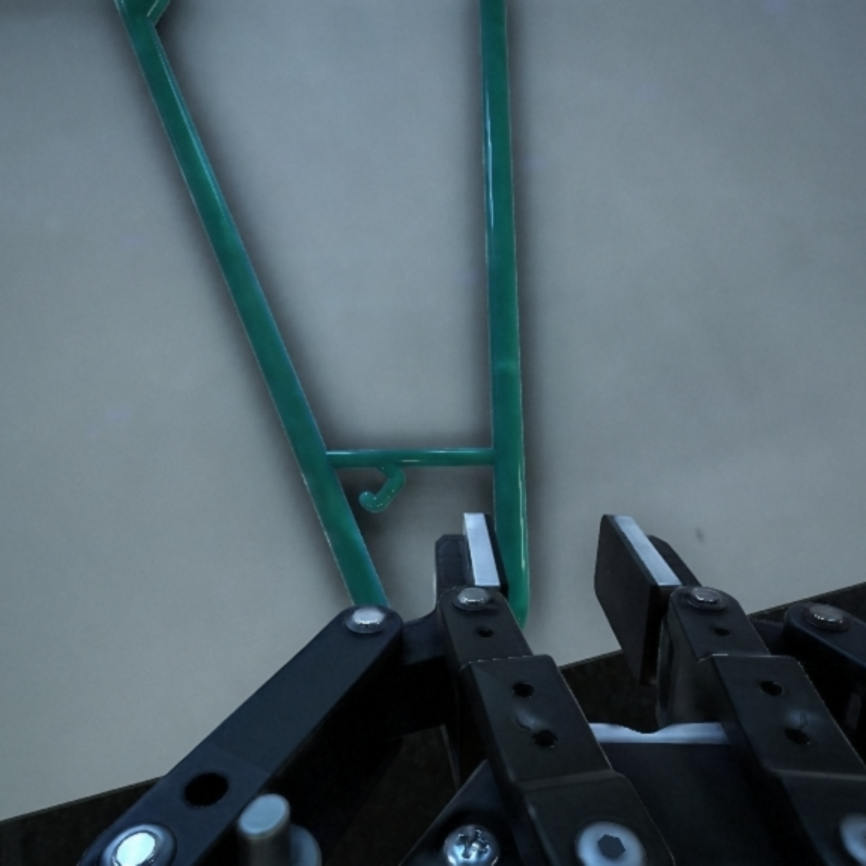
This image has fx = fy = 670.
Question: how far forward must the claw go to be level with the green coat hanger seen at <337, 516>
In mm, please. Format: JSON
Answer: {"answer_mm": 24}

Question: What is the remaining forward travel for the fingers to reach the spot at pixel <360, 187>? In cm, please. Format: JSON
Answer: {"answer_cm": 8.6}

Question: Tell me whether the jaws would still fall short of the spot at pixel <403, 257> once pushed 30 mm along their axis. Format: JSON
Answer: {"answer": true}

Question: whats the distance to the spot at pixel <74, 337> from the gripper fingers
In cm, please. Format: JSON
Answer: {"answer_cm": 15.1}

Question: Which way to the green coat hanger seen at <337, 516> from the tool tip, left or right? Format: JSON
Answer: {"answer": "left"}

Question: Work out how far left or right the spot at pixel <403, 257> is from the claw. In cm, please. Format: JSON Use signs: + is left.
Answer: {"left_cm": 3.4}

